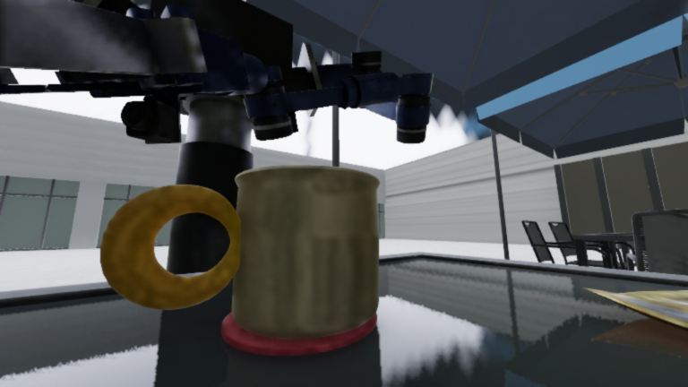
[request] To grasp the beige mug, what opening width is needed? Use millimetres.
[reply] 77
